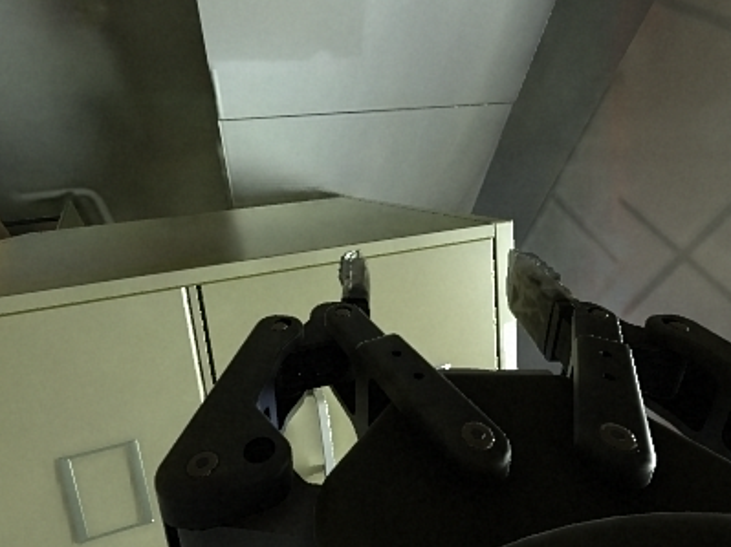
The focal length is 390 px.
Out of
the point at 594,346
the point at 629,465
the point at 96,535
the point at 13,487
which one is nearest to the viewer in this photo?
the point at 629,465

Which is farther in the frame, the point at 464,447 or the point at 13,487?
the point at 13,487

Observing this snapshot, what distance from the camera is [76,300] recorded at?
0.323m

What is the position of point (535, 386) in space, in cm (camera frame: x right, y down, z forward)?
(4.0, 2.6, 9.6)

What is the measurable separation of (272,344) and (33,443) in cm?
37.0

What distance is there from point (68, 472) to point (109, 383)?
0.282ft

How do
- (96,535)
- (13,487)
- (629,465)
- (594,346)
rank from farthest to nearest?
(96,535), (13,487), (594,346), (629,465)

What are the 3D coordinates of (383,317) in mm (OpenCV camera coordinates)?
(18, 42, 412)

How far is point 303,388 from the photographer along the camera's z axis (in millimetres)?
120

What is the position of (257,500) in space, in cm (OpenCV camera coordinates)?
(-1.9, 3.9, 7.3)

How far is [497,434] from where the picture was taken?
75 mm

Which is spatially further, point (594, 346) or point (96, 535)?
point (96, 535)

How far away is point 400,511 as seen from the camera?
0.069 meters

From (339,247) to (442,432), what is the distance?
31.3 centimetres

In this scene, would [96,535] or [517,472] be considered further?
[96,535]

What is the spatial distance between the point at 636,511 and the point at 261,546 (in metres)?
0.063

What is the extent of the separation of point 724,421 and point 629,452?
0.174ft

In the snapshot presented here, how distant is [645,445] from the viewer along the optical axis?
0.074 meters

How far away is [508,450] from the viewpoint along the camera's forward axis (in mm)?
73

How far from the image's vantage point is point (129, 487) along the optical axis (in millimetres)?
374

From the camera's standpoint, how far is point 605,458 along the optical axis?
0.072m

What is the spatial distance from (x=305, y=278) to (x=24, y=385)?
247 mm

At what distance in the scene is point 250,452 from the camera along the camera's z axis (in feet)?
0.256
